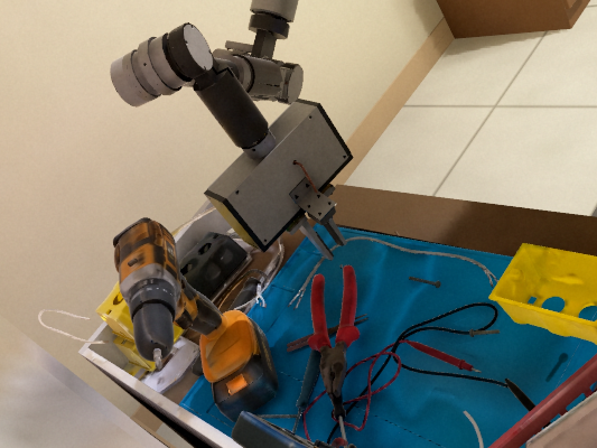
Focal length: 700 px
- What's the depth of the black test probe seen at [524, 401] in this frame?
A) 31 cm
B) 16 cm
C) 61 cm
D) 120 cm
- C
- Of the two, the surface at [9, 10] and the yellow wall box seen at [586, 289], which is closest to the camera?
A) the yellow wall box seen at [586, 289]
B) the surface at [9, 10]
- A
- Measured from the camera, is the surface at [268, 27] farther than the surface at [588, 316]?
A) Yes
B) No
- A
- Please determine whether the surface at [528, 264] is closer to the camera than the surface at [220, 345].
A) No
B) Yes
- B
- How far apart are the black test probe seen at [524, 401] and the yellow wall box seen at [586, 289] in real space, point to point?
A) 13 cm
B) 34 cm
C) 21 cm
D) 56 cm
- A
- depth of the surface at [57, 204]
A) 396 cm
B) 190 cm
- B
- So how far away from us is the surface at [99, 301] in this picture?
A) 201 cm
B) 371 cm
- A
